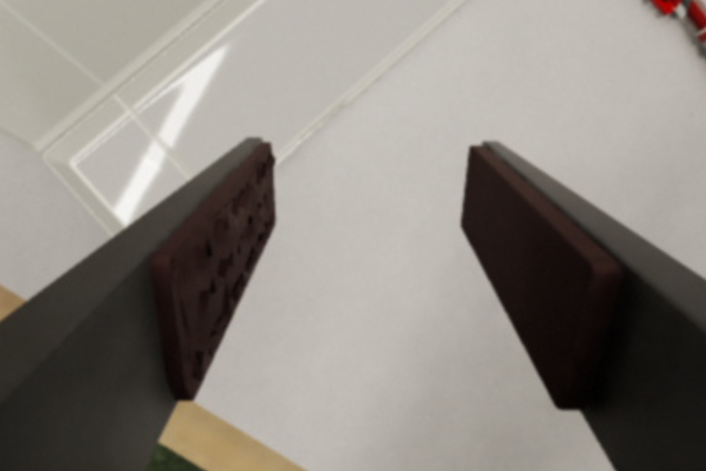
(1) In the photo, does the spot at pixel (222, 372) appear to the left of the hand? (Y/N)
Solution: Y
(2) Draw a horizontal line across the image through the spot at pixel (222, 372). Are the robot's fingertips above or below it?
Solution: The robot's fingertips appear above the spot at pixel (222, 372) in the image.
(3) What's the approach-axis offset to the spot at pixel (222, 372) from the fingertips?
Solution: In the pointing direction, the distance still to close between the jaws and the spot at pixel (222, 372) is 0.072 metres.
